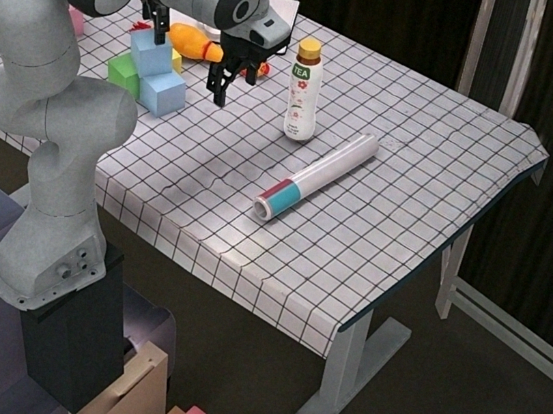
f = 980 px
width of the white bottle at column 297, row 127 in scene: 6cm.
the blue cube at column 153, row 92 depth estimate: 203cm.
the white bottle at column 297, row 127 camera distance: 200cm.
